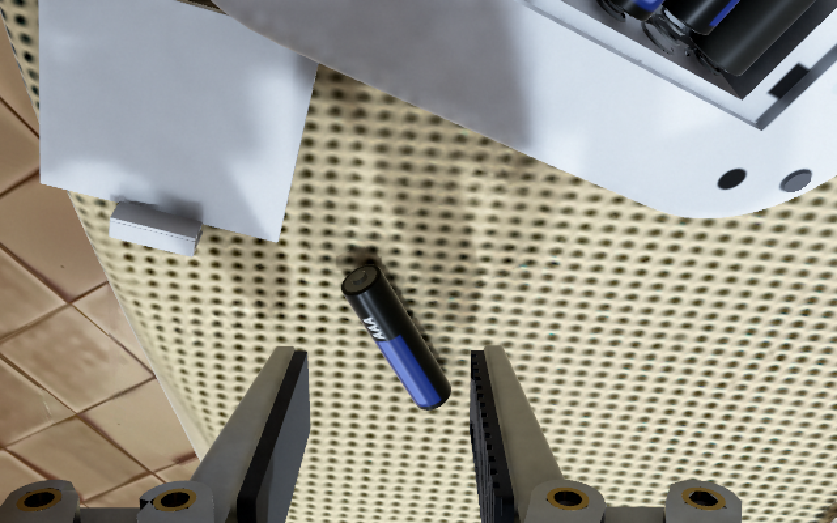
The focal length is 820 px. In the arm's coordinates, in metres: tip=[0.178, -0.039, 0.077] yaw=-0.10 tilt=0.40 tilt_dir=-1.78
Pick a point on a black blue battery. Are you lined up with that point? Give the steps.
Black blue battery: at (399, 330)
Going straight down, the gripper lands at: (393, 353)
Error right in the image ~ 0.001 m
Error up in the image ~ 0.007 m
Image right, in the arm's axes = (cos(yaw), sin(yaw)) = (cos(-0.10), sin(-0.10)) = (0.995, -0.100)
Image up, in the arm's axes = (-sin(yaw), cos(yaw)) = (0.100, 0.995)
Move = error right * image right + error up * image up = 0.001 * (0.995, -0.100) + 0.007 * (0.100, 0.995) = (0.002, 0.007) m
Target = tip + move = (0.178, -0.039) + (0.002, 0.007) = (0.180, -0.032) m
Distance to move = sqrt(0.002**2 + 0.007**2) = 0.007 m
Lined up (within 0.02 m)? 0.007 < 0.02, so yes
